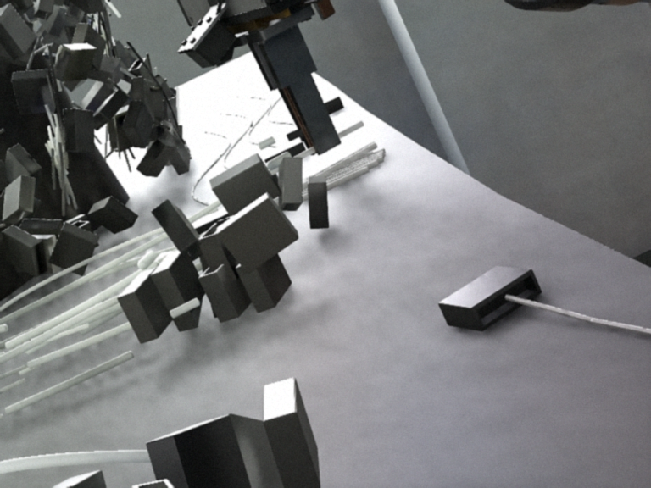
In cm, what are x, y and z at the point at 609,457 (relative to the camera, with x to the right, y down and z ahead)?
(7.6, 5.7, 37.9)

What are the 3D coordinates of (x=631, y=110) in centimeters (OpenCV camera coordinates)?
(51.0, -22.2, 234.9)

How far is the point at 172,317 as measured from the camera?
64.8cm

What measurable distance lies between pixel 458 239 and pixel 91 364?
7.98 inches

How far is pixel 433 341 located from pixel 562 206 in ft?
6.16

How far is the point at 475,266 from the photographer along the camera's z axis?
58.4 centimetres

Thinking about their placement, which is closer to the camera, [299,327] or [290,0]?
[299,327]

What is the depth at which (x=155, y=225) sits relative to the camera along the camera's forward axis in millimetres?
987

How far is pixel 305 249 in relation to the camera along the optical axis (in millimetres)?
736

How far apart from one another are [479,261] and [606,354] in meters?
0.15

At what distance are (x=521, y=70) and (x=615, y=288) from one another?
73.03 inches

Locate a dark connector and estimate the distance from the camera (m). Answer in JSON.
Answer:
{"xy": [482, 295], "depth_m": 0.513}

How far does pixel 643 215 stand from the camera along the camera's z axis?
7.835 ft

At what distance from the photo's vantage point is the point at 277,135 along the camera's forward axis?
1.12m

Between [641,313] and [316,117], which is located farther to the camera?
[316,117]

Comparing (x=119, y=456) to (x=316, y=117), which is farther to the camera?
(x=316, y=117)

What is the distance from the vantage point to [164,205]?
654mm

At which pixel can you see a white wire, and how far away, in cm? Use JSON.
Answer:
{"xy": [648, 330], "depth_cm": 43.9}

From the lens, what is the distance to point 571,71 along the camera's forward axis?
232.2 centimetres
